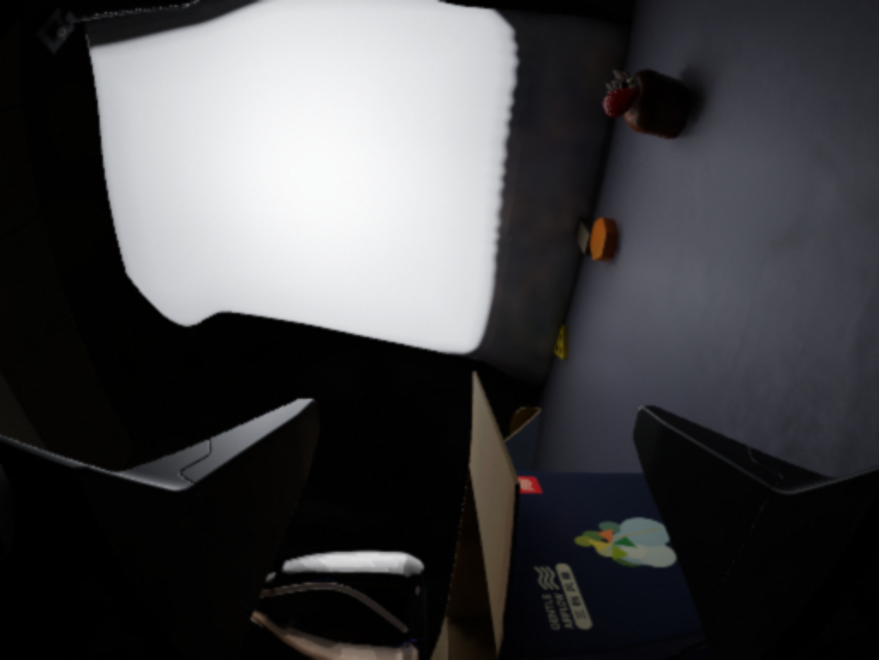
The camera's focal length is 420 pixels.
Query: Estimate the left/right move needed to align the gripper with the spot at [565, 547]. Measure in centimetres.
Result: 4.6 right
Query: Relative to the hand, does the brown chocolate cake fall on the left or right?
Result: right
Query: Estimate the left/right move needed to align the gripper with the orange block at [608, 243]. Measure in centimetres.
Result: 16.2 right
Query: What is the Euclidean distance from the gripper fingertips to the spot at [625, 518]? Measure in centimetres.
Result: 14.6
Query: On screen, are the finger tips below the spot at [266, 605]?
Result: no
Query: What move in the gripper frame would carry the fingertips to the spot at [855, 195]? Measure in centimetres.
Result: 18.2 right; 7.9 up; 4.7 forward
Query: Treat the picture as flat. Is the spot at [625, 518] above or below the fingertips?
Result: below
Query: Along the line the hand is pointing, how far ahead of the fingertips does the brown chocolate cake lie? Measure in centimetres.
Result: 22.7
